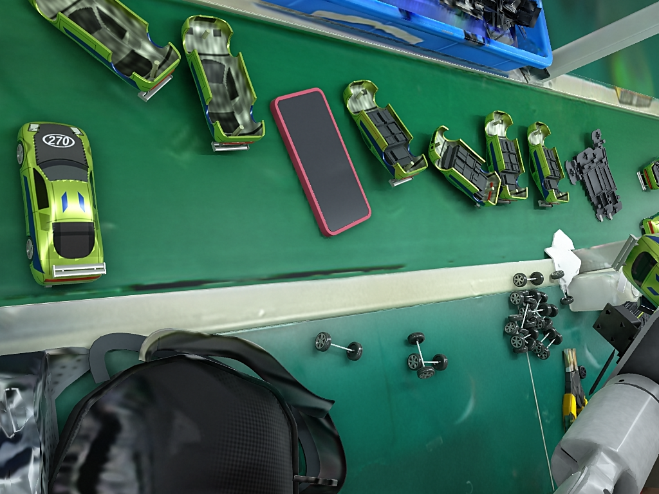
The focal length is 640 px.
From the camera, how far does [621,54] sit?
4.549 feet

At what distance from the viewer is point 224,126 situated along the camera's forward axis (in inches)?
25.56

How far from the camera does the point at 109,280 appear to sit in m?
0.557

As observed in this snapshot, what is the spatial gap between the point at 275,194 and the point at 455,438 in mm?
380

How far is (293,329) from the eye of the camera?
2.185ft

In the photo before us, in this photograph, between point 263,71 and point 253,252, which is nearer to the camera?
point 253,252

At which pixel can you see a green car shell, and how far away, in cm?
(455, 163), 87.2 cm

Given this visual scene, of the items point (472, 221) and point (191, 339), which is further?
point (472, 221)

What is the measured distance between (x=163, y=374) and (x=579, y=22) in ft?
3.714

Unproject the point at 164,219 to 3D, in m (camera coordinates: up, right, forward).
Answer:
(0.026, -0.156, 0.603)

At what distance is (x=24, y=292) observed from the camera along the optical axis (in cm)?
51.0

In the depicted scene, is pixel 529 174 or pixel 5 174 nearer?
pixel 5 174

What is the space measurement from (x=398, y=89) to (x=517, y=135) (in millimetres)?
283

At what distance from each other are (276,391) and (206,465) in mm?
109

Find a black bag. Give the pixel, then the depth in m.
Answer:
(154,430), 0.493 m

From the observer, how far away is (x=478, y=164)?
0.903 m

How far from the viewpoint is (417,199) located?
33.57 inches

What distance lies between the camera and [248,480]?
52.9cm

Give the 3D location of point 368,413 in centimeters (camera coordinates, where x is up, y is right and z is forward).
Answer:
(-18.6, 4.3, 71.1)

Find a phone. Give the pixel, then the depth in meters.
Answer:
(315, 148), 0.735 meters

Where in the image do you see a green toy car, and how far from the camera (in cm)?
(45, 169), 50.9 cm
